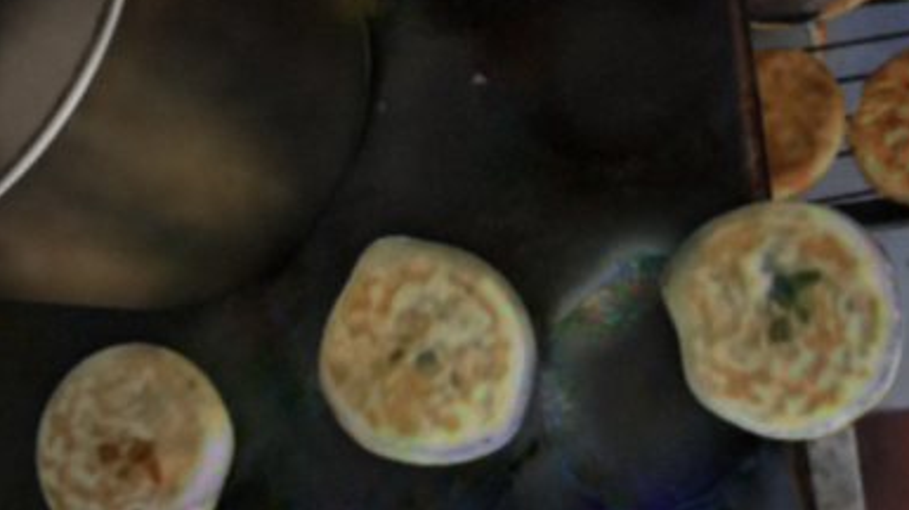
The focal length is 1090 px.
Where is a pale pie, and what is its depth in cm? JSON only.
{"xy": [400, 388], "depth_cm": 59.4}
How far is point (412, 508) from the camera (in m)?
0.61
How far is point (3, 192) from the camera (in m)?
0.40
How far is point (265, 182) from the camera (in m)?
0.56
